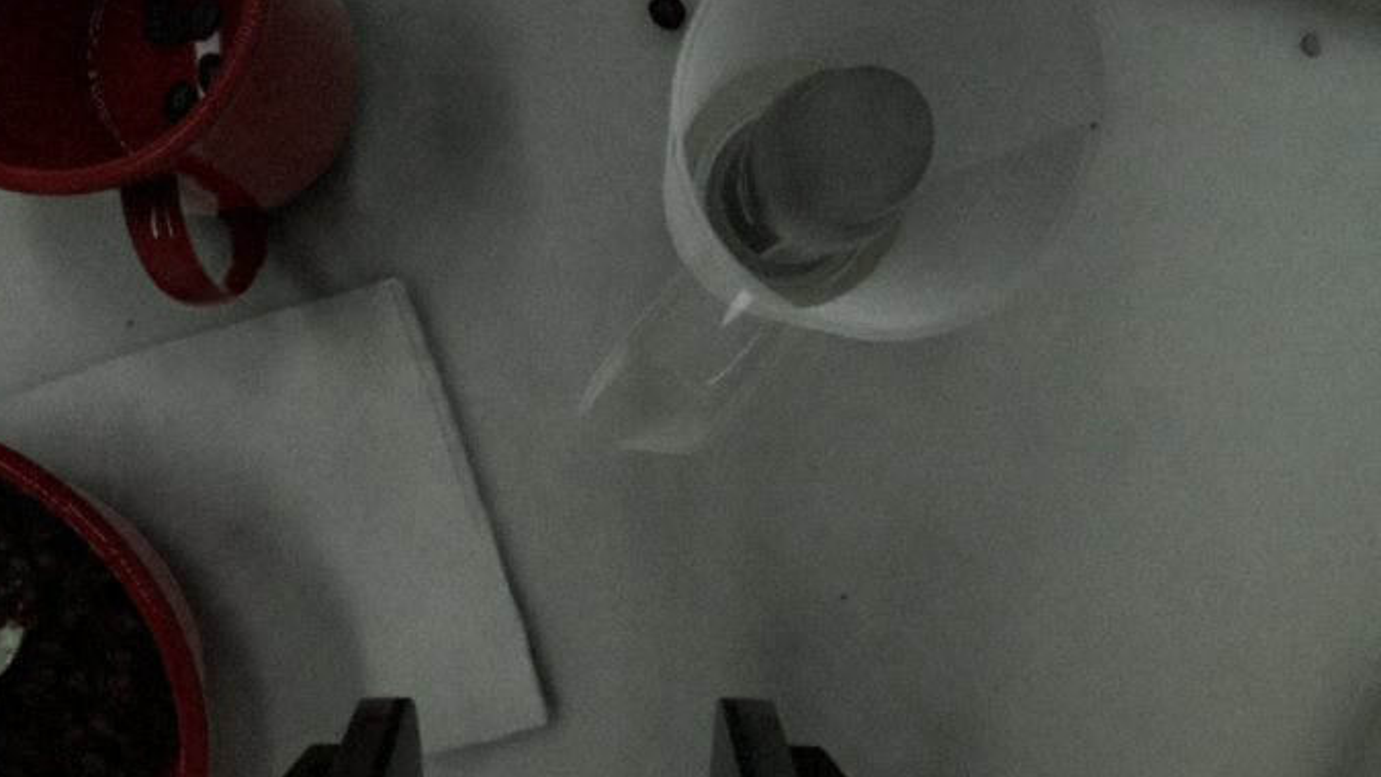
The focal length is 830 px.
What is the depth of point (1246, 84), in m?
0.23
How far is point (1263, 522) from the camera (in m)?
0.25
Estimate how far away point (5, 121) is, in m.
0.19
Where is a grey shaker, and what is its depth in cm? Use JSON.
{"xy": [848, 176], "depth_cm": 16.3}
